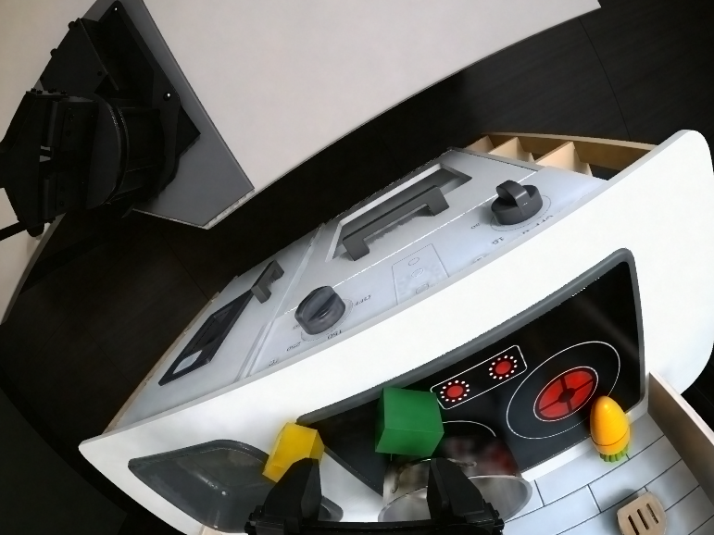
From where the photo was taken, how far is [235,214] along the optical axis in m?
0.751

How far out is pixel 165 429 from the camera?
262 millimetres

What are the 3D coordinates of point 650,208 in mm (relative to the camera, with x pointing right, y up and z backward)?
(199, 36, -162)

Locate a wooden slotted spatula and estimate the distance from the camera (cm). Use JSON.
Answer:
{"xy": [631, 509], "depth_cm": 16.5}

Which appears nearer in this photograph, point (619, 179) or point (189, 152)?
point (619, 179)

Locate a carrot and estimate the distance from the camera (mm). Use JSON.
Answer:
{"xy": [604, 415], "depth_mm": 201}

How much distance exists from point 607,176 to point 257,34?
84.9cm

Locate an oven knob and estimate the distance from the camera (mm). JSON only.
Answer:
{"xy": [312, 311], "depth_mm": 262}

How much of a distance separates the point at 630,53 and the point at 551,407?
3.006ft

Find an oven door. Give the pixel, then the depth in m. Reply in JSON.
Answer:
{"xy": [382, 236], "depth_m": 0.388}

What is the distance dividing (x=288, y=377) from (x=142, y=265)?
826 millimetres

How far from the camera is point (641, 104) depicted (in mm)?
579

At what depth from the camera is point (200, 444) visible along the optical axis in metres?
0.262

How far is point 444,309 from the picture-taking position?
195 millimetres

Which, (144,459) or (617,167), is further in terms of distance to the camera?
(144,459)

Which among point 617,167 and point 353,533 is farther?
point 617,167

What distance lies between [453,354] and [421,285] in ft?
0.180

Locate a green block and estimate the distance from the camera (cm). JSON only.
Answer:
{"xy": [413, 413], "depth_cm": 19.5}

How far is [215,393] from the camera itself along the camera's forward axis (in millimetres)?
241

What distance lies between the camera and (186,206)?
0.300m

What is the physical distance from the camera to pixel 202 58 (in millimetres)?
248

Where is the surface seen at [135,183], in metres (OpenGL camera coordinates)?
(-0.205, 0.073, -0.255)
